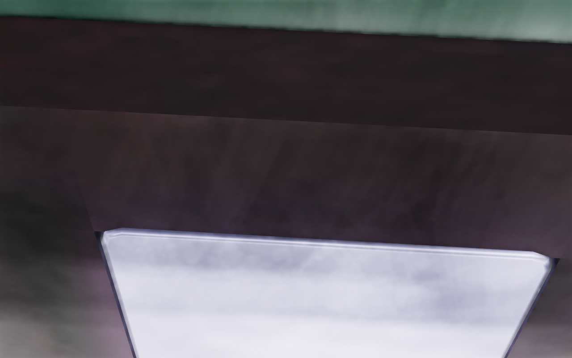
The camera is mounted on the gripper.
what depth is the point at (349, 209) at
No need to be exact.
4in
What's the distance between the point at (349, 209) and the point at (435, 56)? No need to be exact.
1in
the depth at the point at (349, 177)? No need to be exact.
4in
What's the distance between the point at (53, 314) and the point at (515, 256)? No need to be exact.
3in
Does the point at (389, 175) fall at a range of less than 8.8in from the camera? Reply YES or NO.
YES
